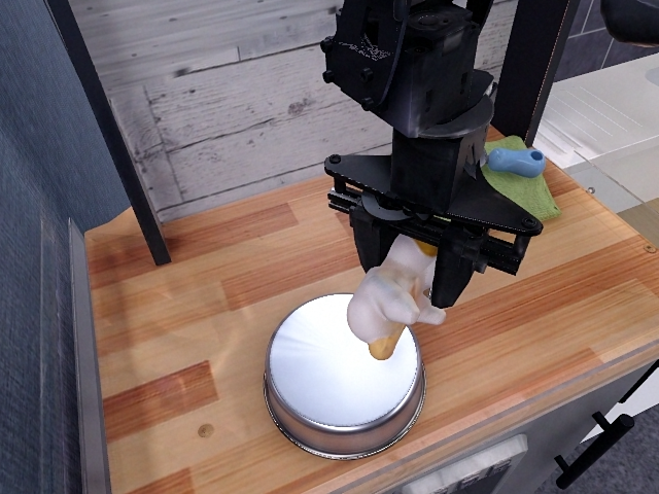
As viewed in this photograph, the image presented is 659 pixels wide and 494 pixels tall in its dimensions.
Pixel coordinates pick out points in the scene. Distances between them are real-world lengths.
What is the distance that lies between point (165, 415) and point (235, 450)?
0.159 feet

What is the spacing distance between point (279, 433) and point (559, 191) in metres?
0.292

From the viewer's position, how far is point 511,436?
36.8 cm

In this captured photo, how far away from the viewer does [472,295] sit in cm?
32.6

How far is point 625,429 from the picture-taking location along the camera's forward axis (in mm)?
388

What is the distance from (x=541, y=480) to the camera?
576 millimetres

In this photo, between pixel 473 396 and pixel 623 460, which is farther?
pixel 623 460

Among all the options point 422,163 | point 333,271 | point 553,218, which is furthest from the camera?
point 553,218

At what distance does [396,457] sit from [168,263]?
212 mm

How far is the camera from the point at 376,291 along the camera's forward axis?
0.229 m

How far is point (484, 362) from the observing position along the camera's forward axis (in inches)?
11.48

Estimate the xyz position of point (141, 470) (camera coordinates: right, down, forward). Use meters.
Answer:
(-0.101, 0.121, 0.258)

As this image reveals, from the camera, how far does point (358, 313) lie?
0.231 metres

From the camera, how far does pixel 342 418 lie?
0.244 metres

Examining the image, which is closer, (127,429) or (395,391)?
(395,391)

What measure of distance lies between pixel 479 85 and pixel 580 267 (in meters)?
0.209

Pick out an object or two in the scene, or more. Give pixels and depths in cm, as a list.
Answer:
- scoop (518, 165): 38.0 cm

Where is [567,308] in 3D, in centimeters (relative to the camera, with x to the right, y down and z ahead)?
(15.8, 4.1, 31.6)
